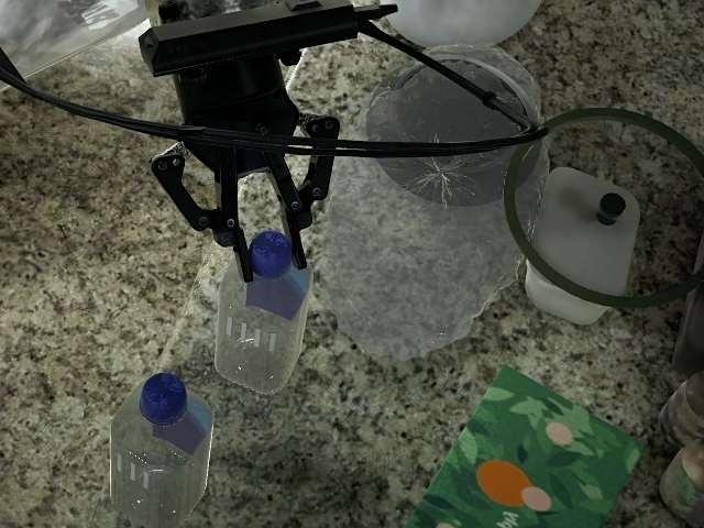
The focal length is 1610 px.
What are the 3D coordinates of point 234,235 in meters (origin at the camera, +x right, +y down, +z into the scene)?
(-0.082, -0.020, 1.129)

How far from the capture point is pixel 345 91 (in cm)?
143.7

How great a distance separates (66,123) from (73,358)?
9.70 inches

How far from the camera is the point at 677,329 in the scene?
4.451ft

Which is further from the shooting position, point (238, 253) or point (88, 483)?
point (88, 483)

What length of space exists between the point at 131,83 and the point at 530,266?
1.551 ft

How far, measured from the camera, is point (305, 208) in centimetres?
113.9

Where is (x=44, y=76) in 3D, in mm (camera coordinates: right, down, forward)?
(-294, -179, 1544)

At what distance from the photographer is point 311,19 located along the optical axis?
40.58 inches

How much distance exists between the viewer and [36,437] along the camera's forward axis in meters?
1.36

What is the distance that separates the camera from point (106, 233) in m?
1.47

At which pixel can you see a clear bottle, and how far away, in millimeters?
(152, 484), 1127 millimeters

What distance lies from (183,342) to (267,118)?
0.821ft

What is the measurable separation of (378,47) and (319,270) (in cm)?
24.2

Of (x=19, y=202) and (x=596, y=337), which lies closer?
(x=596, y=337)

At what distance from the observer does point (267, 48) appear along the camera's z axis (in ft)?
3.36

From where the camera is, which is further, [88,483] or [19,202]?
[19,202]

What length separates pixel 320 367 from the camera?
4.256ft
